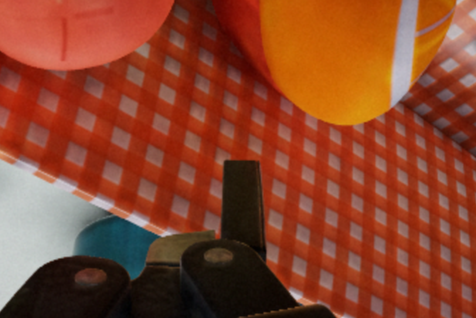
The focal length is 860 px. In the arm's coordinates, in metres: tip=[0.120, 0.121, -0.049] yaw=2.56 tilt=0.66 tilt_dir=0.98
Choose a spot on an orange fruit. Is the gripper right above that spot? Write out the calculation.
Orange fruit: pixel (323, 4)
Where the gripper would land: (380, 68)
Offset right in the picture ≈ -0.014 m
Offset up in the picture ≈ 0.011 m
Picture right, in the arm's axes = (cos(yaw), sin(yaw)) = (cos(2.56), sin(2.56)) = (-0.836, 0.549)
Picture up, in the arm's axes = (-sin(yaw), cos(yaw)) = (-0.549, -0.836)
Move = offset right × picture right + offset up × picture up = -0.014 × (-0.836, 0.549) + 0.011 × (-0.549, -0.836) = (0.006, -0.017) m
Target = tip + move = (0.120, 0.121) + (0.006, -0.017) = (0.126, 0.104) m
Distance to move = √(0.006² + (-0.017)²) = 0.018 m
Lined up (within 0.02 m)? 0.018 < 0.02, so yes
